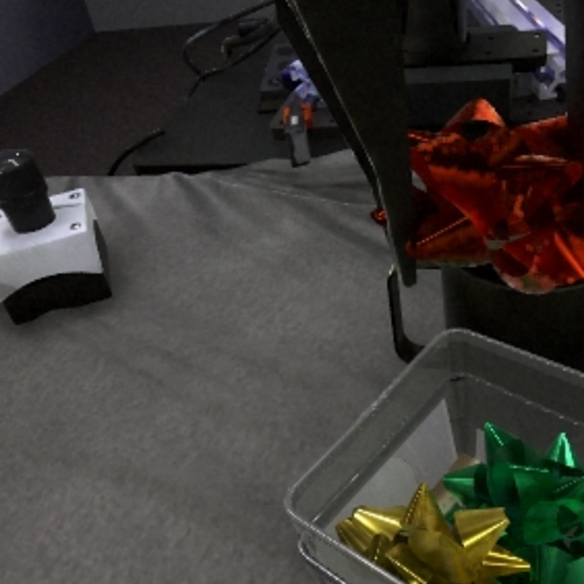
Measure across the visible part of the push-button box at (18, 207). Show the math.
Real size ≈ 11.1 cm
Edge pixels: (2, 151), (49, 311)
Apparent size = √((49 − 2)² + (311 − 151)²) = 167 px
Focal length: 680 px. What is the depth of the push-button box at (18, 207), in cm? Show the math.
Distance = focal length × real size ÷ apparent size = 680 × 11.1 ÷ 167 = 45.2 cm
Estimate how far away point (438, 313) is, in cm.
42.6
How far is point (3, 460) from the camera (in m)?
0.383
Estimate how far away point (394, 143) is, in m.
0.134
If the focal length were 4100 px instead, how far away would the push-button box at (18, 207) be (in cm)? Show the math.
Distance = focal length × real size ÷ apparent size = 4100 × 11.1 ÷ 167 = 272.5 cm
